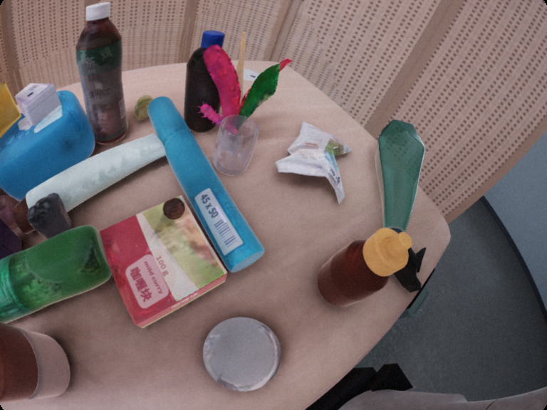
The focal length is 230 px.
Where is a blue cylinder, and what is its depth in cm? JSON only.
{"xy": [204, 191], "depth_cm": 23.8}
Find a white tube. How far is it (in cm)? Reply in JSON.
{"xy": [73, 191], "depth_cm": 19.3}
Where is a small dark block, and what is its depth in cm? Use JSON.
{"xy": [48, 216], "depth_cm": 15.7}
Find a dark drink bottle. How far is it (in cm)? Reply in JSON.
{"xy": [100, 102], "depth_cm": 22.4}
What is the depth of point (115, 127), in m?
0.269
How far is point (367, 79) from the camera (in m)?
0.744
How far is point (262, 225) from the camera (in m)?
0.286
